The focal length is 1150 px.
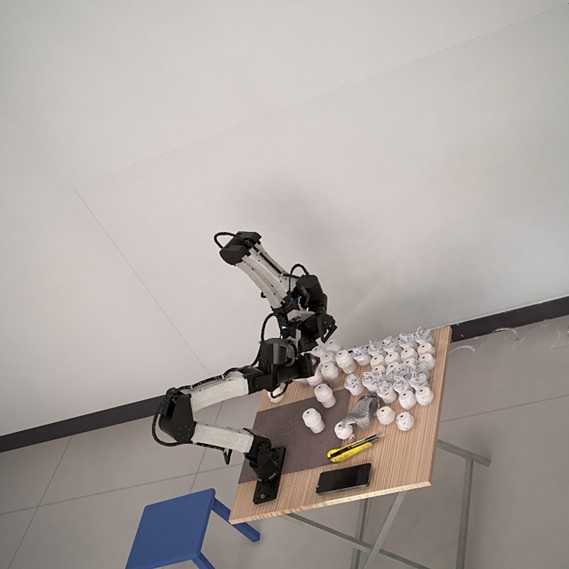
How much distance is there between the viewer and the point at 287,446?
3.31m

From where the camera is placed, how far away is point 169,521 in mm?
3740

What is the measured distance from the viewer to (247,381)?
10.140ft

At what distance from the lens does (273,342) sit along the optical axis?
3.13 meters

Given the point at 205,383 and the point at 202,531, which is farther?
the point at 202,531

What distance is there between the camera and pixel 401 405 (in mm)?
3187

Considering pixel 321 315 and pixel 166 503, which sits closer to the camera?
pixel 321 315

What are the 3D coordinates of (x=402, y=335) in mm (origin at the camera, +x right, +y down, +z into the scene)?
(344, 150, 3345)

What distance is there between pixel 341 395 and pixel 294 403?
0.544ft

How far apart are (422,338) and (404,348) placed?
6.6 cm

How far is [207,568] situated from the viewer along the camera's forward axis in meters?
3.60

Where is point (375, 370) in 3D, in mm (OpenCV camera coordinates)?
(263, 248, 3329)

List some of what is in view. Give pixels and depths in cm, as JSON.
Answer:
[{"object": "low stool", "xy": [166, 540], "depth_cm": 367.4}, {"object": "black smartphone", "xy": [330, 484], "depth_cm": 307.2}, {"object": "yellow utility knife", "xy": [344, 455], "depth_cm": 313.4}, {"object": "gray knitted cloth", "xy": [360, 418], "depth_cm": 317.8}]

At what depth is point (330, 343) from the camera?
3.50 meters

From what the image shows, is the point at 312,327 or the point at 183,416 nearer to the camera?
the point at 183,416

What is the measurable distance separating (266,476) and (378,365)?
0.46m

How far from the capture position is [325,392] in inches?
130.86

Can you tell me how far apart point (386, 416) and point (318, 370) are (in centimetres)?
33.5
